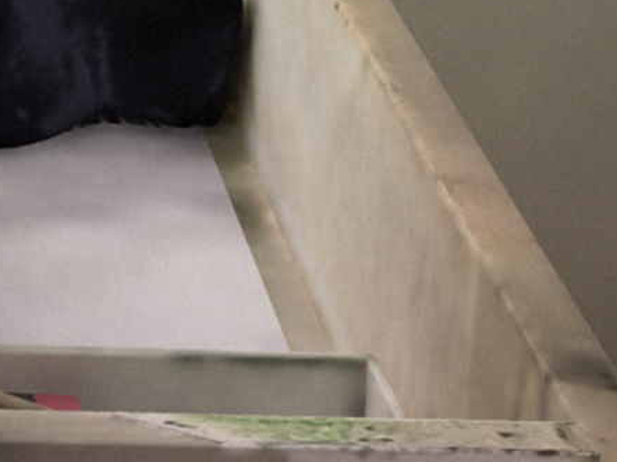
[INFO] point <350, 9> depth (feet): 4.0
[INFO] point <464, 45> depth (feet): 9.3
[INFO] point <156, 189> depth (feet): 4.4
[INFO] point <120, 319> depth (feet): 4.0
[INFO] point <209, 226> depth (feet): 4.3
